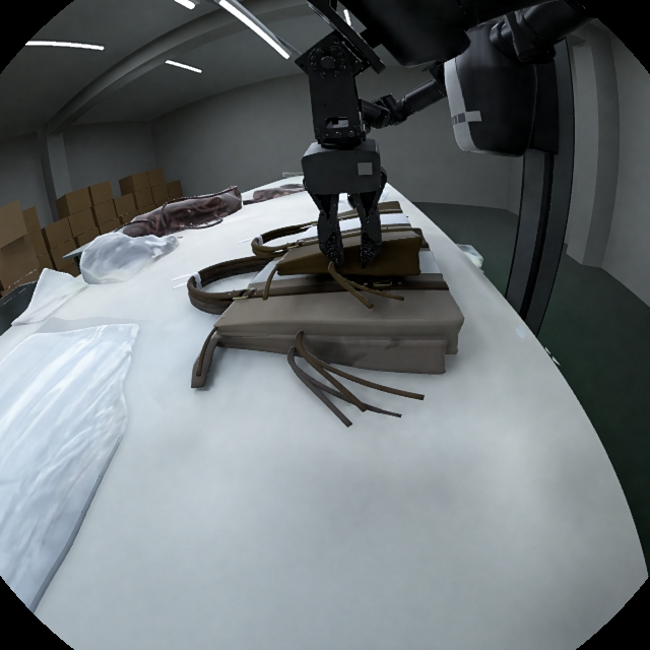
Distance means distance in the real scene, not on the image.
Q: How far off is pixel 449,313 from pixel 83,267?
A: about 1220 mm
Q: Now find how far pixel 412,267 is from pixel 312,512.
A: about 316 mm
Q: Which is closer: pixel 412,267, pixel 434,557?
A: pixel 434,557
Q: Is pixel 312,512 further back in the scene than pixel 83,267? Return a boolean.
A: false
